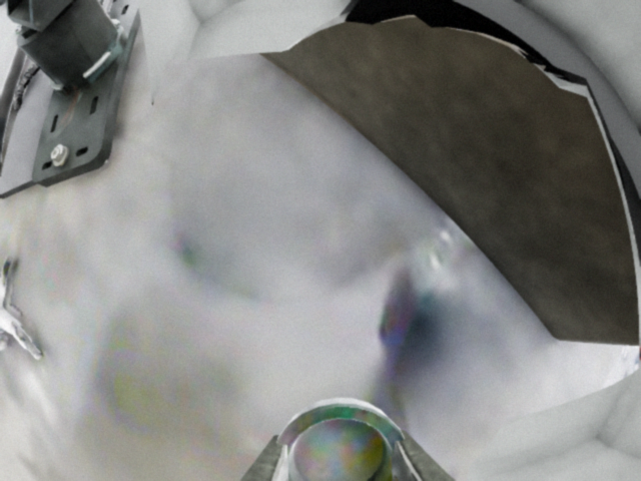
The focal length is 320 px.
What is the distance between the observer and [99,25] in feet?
0.453

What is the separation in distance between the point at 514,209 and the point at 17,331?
0.927 ft

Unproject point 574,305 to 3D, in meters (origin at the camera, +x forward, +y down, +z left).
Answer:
(0.105, 0.028, -0.112)

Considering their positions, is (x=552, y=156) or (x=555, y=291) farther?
(x=555, y=291)

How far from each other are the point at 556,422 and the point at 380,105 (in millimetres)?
136

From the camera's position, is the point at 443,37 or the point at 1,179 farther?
the point at 1,179

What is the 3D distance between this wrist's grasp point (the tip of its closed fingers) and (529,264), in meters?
0.108

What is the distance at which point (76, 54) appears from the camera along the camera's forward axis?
0.136 meters

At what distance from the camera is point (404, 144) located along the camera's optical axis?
13.8 cm

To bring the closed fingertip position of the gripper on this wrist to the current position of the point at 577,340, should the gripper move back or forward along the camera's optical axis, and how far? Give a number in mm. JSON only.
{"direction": "forward", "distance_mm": 31}

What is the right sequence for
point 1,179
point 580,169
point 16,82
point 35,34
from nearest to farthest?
1. point 580,169
2. point 35,34
3. point 1,179
4. point 16,82

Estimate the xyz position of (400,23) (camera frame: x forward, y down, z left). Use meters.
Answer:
(0.082, -0.069, -0.025)

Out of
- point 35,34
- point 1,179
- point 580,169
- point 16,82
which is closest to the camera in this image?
point 580,169

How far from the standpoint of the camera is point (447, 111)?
3.87 inches

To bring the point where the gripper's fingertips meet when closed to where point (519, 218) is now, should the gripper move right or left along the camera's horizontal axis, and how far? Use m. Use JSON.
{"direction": "right", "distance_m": 0.071}

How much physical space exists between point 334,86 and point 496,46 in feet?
0.312

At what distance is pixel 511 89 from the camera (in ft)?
0.227

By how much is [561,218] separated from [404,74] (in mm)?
75

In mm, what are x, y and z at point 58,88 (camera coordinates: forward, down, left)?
(151, -108, 186)

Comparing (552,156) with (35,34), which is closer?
(552,156)

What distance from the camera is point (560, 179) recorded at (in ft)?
0.248

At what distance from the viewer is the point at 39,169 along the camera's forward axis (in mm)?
149

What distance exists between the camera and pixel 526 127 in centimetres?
7.4

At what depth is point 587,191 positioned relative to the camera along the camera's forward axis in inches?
2.70

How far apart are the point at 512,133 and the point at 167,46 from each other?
97 mm

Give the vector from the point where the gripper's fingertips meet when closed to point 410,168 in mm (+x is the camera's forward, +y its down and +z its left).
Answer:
(62, -102, -38)

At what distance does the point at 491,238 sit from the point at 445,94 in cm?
7.3
